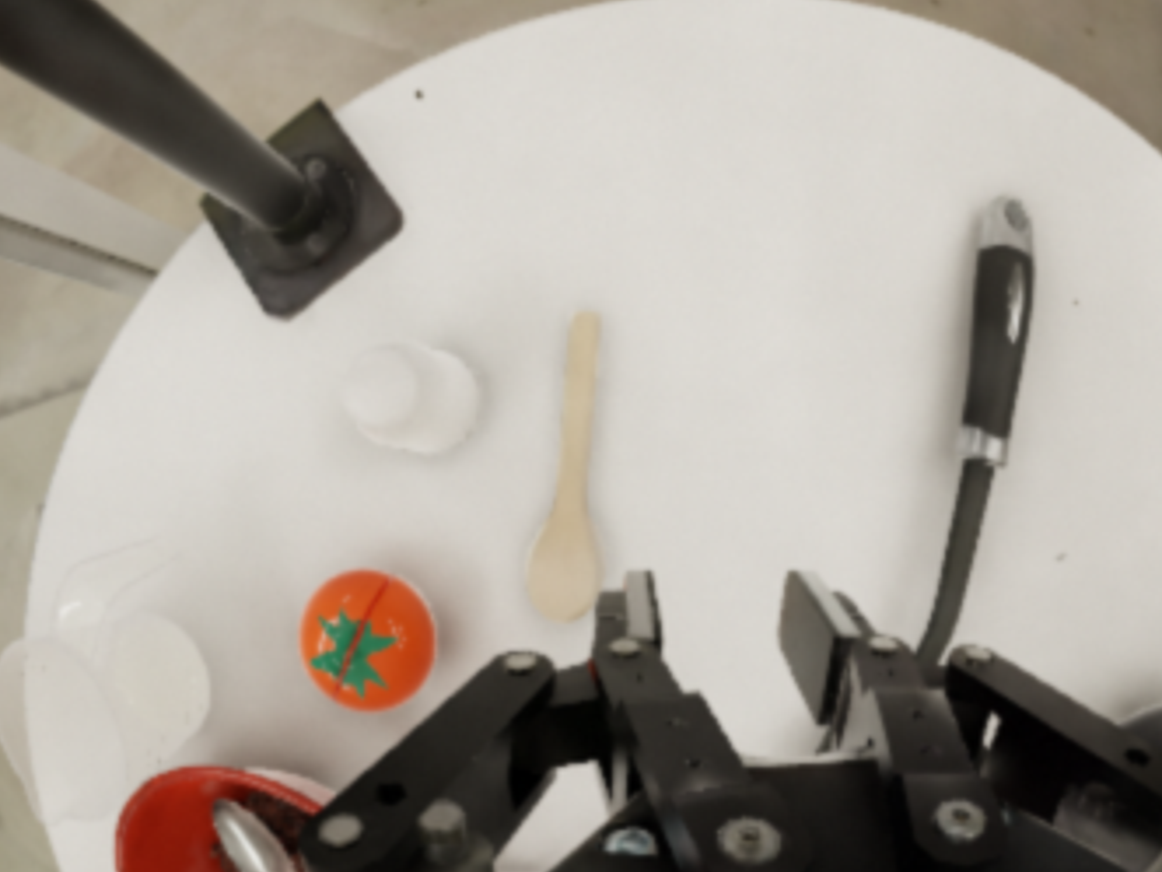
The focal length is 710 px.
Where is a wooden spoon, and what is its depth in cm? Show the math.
Location: (565, 590)
Endpoints: (565, 368), (565, 622)
Span in pixels = 622 − 368 = 254 px
Actual span ≈ 10.6 cm
Distance from the camera = focal length × actual span ÷ span in pixels = 710 × 10.6 ÷ 254 = 29.6 cm
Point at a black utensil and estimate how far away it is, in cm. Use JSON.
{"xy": [1002, 267], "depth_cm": 25.7}
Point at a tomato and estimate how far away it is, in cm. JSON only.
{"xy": [316, 646], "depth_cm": 25.7}
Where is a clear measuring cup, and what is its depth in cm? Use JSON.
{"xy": [54, 719], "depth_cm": 25.9}
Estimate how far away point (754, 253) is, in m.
0.283
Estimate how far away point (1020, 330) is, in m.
0.254
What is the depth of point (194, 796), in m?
0.287
